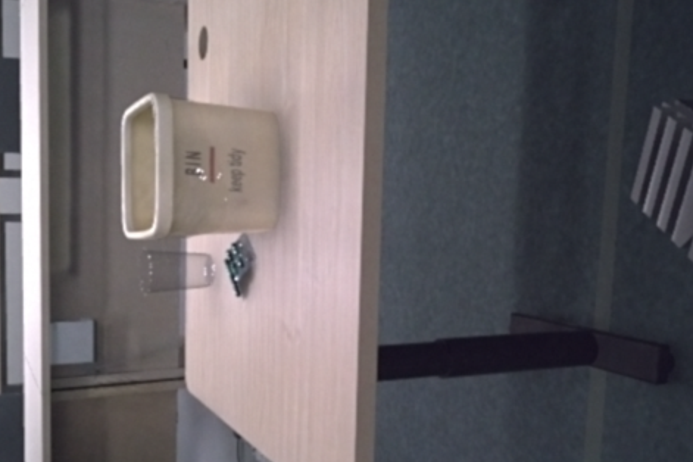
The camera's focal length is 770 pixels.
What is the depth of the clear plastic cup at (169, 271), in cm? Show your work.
Physical span: about 11.3 cm
Edge pixels: (140, 271), (214, 271)
Span in the image = 214 - 140 = 74 px
Depth = focal length * physical span / span in the image = 770 * 11.3 / 74 = 117.6 cm
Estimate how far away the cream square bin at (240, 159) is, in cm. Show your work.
Physical span: about 14.6 cm
Edge pixels: (217, 233), (229, 106)
Span in the image = sqrt((229 - 217)^2 + (233 - 106)^2) = 128 px
Depth = focal length * physical span / span in the image = 770 * 14.6 / 128 = 87.8 cm
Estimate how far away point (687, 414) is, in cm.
112.3
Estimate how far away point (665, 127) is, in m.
0.093
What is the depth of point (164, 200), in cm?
83.9
